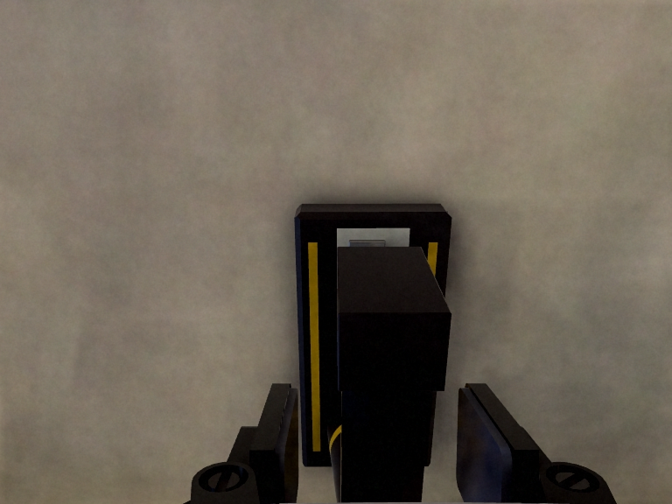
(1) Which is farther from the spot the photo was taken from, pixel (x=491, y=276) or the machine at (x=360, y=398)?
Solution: pixel (x=491, y=276)
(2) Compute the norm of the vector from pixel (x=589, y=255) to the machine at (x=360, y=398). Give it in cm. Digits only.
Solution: 11.3
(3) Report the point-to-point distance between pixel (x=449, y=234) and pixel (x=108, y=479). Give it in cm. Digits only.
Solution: 18.3
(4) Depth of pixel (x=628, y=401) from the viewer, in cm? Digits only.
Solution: 20.6
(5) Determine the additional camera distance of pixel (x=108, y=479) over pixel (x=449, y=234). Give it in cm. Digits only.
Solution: 5.5
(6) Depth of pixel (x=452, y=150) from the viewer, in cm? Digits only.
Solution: 16.8
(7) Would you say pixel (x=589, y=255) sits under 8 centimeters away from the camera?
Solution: no
